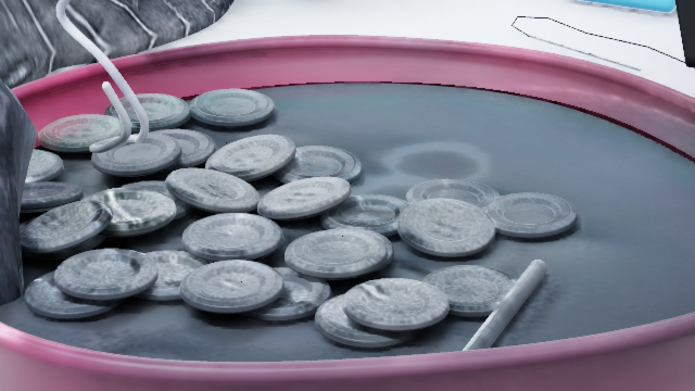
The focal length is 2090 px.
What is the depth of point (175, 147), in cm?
56.5
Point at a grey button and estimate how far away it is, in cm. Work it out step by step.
Location: (463, 224)
Endpoints: (397, 227), (494, 227)
Apparent span = 494 - 397 = 97 px
Real span ≈ 2.5 cm
Depth = focal length × real span / apparent span = 2090 × 2.5 / 97 = 53.9 cm
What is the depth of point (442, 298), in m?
0.485
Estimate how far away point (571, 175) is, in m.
0.569
